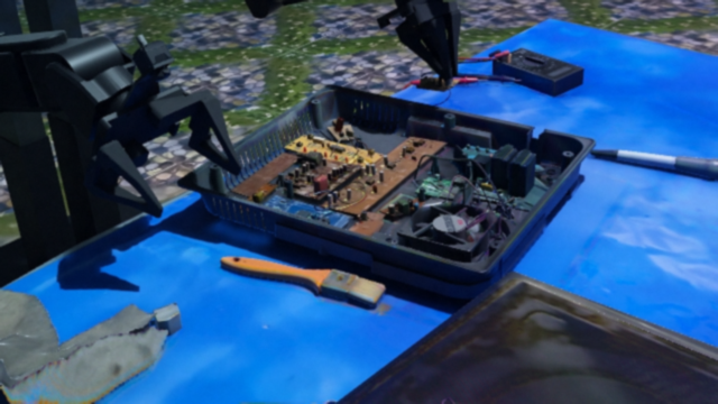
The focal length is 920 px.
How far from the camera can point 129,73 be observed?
0.909 metres

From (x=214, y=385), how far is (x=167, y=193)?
1.785m

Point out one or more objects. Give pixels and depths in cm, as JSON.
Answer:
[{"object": "multimeter", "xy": [537, 70], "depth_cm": 126.9}, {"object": "dark brown circuit board", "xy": [318, 176], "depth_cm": 99.8}, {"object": "grey plastic chassis", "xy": [328, 102], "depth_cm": 118.1}, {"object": "orange handled brush", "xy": [350, 284], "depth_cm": 86.2}, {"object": "long brown circuit board", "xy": [399, 165], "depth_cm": 106.1}, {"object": "small reddish brown board", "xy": [254, 181], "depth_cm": 104.4}]

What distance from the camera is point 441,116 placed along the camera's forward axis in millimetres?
1117

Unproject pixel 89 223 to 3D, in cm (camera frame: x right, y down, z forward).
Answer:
(-45.7, 3.7, 155.2)

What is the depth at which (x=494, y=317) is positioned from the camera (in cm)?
70.9

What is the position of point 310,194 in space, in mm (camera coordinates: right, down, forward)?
(-54, -8, 1004)

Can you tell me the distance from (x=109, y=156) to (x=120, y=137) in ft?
0.219

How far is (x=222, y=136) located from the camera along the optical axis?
3.012ft

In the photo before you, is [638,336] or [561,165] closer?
[638,336]

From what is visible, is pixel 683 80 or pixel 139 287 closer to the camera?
pixel 139 287

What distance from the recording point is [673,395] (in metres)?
0.626

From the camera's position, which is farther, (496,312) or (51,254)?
(51,254)

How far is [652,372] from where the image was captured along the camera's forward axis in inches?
25.52

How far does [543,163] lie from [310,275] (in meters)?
0.339

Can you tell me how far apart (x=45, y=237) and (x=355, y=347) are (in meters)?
0.843

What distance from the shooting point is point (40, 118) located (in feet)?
4.603

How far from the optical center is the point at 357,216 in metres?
0.974
